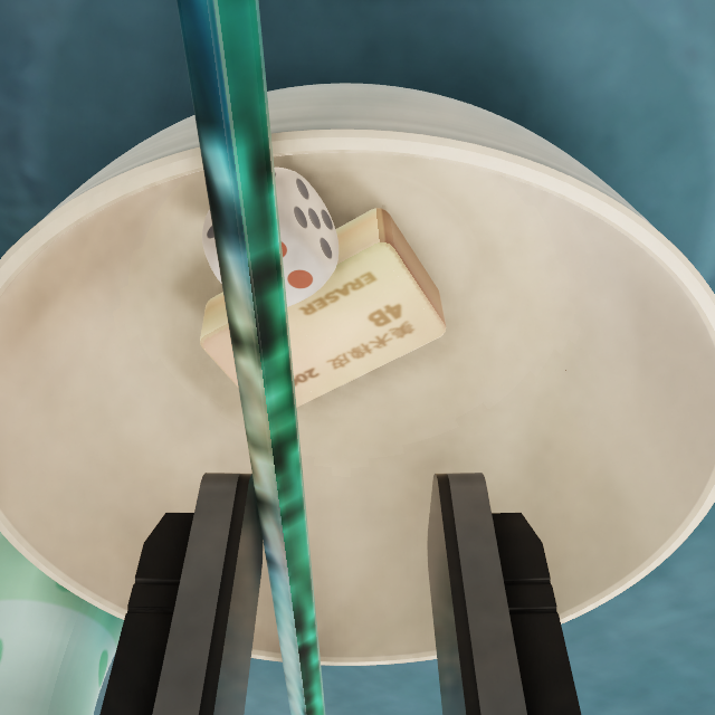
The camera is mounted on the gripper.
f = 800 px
The z-distance from the camera to the green patterned pencil at x=275, y=436 is 4.1 inches.
The camera sees the point at x=468, y=678 at a depth of 3.5 inches.
The depth of the point at x=135, y=276 is 5.8 inches.
The point at x=402, y=206 lies at roughly 5.8 inches from the camera.
